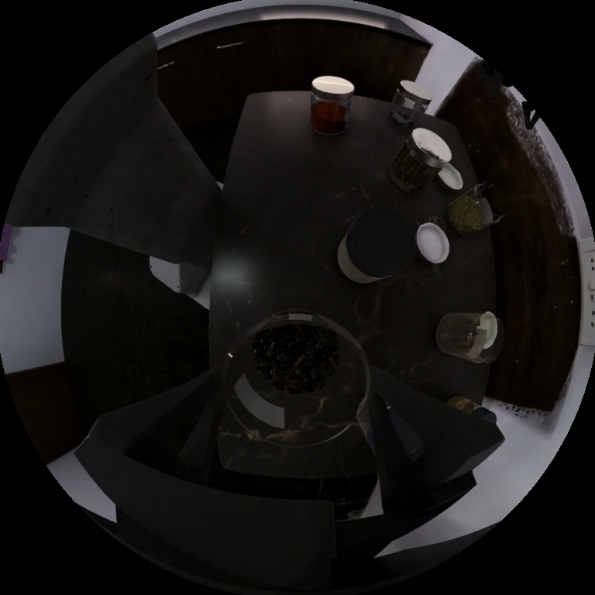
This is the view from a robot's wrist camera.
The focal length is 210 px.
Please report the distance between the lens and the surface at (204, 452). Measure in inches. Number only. 2.9
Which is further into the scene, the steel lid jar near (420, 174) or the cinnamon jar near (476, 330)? steel lid jar
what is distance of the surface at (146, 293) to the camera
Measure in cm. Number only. 109.1
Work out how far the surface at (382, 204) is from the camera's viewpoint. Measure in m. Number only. 0.335
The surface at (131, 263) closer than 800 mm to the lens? No
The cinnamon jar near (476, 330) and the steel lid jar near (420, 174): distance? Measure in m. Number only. 0.266
